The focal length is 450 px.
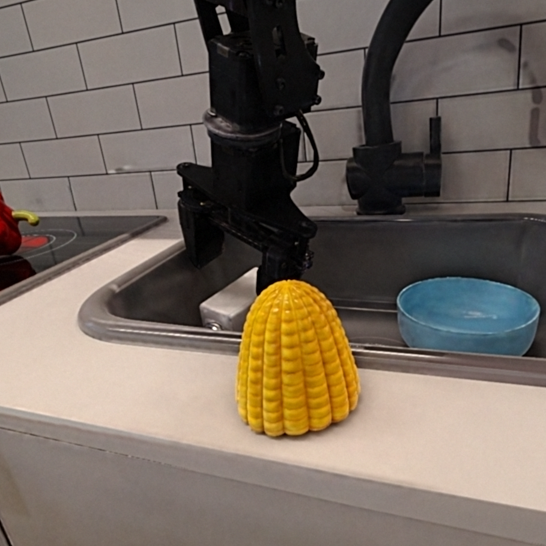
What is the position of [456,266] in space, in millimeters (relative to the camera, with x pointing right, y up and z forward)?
(126, 4, 307)

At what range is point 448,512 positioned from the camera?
10.6 cm

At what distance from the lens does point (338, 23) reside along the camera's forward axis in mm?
340

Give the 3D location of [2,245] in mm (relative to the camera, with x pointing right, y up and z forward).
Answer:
(-190, 19, 314)

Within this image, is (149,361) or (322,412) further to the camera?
(149,361)

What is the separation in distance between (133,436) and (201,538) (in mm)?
43

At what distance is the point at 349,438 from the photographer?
12.4 centimetres

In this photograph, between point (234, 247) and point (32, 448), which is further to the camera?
point (234, 247)

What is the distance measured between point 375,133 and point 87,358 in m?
0.245

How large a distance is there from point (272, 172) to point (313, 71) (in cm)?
5.6

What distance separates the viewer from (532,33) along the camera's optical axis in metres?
0.303

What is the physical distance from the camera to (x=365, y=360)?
15.5 centimetres

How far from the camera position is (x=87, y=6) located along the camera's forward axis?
15.86 inches

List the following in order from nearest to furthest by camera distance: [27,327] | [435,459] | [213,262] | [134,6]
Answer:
1. [435,459]
2. [27,327]
3. [213,262]
4. [134,6]

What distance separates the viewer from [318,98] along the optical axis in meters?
0.219

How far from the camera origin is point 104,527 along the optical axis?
0.164m

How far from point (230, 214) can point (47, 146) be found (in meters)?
0.321
